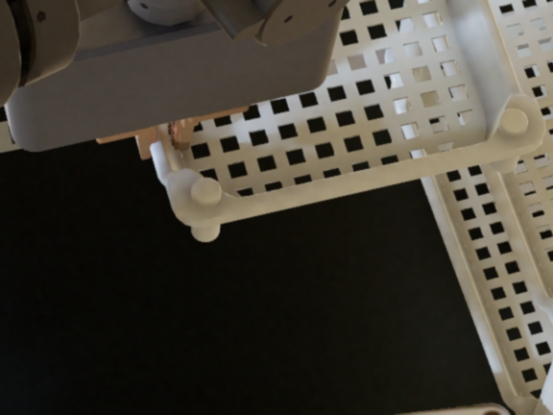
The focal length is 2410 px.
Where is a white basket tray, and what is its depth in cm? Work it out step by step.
Location: (513, 115)
Endpoints: (150, 150), (512, 67)
Span in pixels = sqrt((512 - 150)**2 + (150 - 67)**2) = 371 px
True span ~ 17.4 cm
Depth = focal length * true span / span in pixels = 2410 * 17.4 / 371 = 113.0 cm
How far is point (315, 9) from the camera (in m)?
0.830
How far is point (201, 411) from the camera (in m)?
1.464
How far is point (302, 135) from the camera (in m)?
1.126
